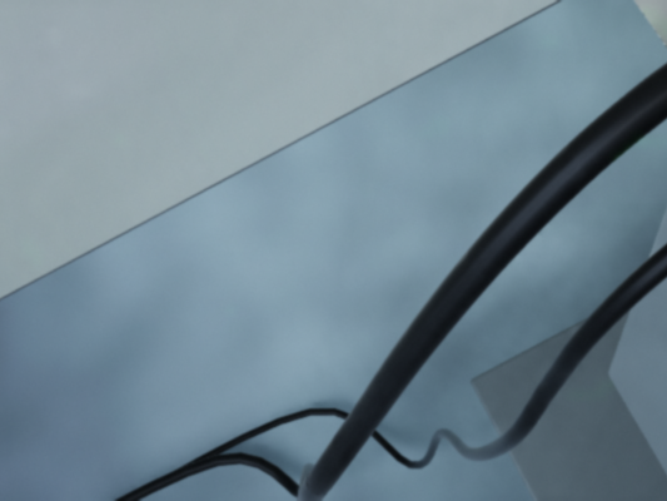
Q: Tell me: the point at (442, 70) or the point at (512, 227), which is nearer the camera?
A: the point at (512, 227)
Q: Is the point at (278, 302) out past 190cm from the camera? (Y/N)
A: N
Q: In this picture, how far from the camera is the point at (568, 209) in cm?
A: 96.0cm
